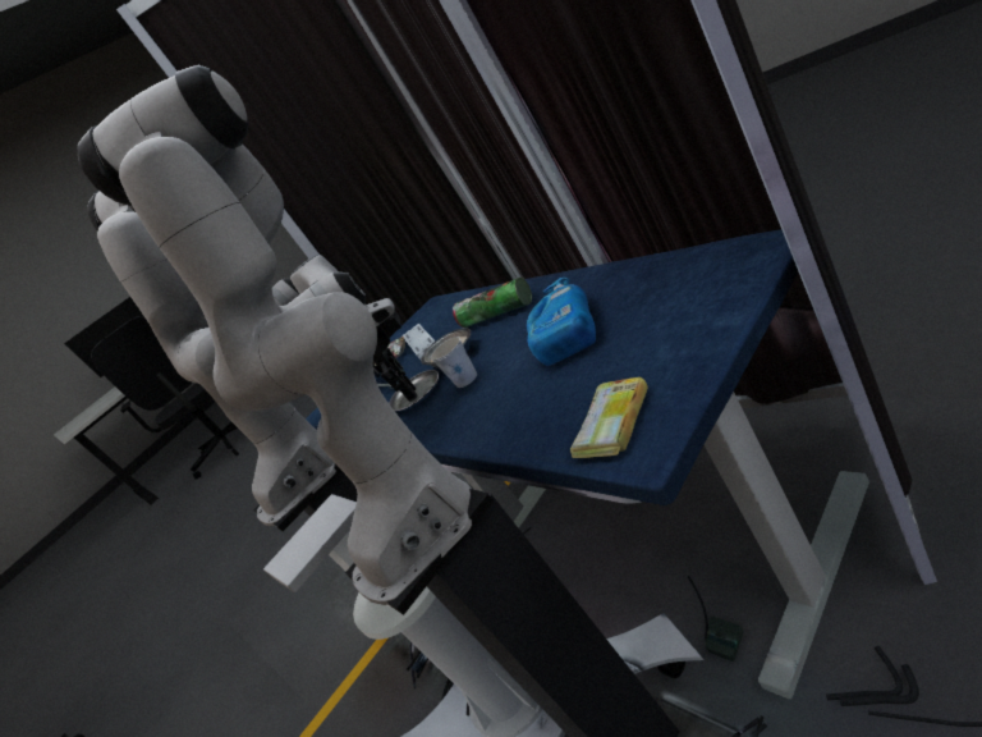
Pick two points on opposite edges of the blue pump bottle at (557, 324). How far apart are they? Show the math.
Actual size ≈ 12.8 cm
Edges: (528, 339), (589, 309)
Size in pixels = √((589 − 528)² + (339 − 309)²) = 68 px
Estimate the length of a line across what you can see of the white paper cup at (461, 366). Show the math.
Actual size ≈ 10.5 cm
Edges: (441, 344), (473, 379)
Size in pixels = √((473 − 441)² + (379 − 344)²) = 47 px
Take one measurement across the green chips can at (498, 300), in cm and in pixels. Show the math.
Actual size ≈ 20.0 cm
Edges: (456, 318), (530, 288)
Size in pixels = √((530 − 456)² + (318 − 288)²) = 80 px
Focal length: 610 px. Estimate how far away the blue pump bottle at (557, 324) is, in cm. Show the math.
Depth = focal length × actual size / size in pixels = 610 × 12.8 / 68 = 114.8 cm
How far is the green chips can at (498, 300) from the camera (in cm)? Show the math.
Depth = focal length × actual size / size in pixels = 610 × 20.0 / 80 = 152.5 cm
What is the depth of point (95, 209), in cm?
115.6
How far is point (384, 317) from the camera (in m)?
1.198
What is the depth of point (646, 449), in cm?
80.8
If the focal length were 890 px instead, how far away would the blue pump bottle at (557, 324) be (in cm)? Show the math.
Depth = focal length × actual size / size in pixels = 890 × 12.8 / 68 = 167.5 cm
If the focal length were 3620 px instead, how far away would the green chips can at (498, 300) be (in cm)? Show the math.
Depth = focal length × actual size / size in pixels = 3620 × 20.0 / 80 = 905.0 cm
